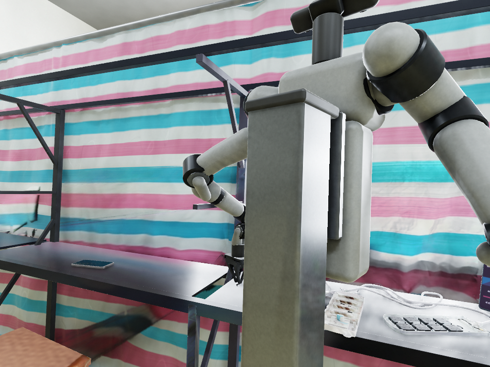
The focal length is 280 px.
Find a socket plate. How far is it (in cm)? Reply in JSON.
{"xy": [436, 323], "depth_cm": 77.9}
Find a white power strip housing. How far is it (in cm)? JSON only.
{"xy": [339, 317], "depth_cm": 76.4}
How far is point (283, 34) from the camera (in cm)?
78.6
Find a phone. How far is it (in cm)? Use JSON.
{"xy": [101, 263], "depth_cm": 123.6}
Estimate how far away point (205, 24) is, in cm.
133.8
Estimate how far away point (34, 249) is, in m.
1.474
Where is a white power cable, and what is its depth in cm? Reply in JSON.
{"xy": [358, 291], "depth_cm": 97.4}
